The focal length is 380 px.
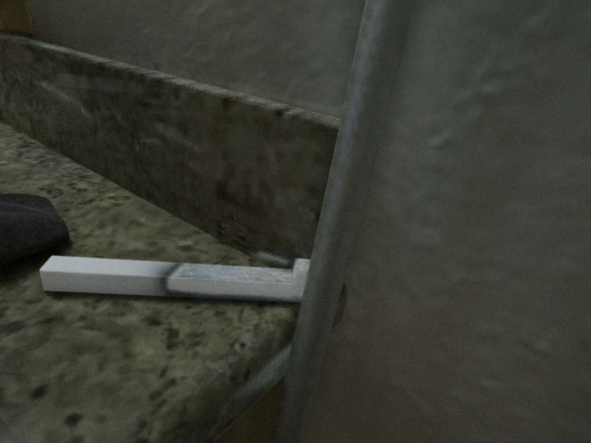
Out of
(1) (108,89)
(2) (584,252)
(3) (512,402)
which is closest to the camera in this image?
(2) (584,252)

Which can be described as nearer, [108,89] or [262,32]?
[262,32]

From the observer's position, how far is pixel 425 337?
176 mm

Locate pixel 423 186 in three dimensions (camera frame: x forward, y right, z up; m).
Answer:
(0.156, 0.053, 0.014)

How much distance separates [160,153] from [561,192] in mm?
196

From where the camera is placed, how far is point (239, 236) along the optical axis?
201 millimetres

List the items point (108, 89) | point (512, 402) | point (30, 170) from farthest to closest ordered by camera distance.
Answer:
point (30, 170) > point (108, 89) > point (512, 402)

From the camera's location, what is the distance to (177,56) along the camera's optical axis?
221mm

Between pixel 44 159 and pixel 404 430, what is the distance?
0.996 feet

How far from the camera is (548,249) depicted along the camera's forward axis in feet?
0.445

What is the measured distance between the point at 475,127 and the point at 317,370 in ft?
0.358

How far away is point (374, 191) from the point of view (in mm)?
170

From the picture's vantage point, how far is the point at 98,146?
0.263 meters

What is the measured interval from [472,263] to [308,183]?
7.5cm

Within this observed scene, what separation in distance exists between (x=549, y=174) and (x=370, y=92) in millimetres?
72

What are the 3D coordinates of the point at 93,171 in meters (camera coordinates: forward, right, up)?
(0.276, -0.147, 0.036)

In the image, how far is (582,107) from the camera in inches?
4.69

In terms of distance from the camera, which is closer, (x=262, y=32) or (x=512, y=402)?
(x=512, y=402)

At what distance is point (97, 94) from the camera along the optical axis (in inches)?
9.70

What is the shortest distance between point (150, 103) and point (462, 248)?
0.181 metres

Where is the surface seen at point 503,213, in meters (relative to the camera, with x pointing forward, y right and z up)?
(0.141, 0.077, 0.003)

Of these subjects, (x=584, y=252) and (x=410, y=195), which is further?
(x=410, y=195)

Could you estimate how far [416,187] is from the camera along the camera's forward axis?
0.158 metres
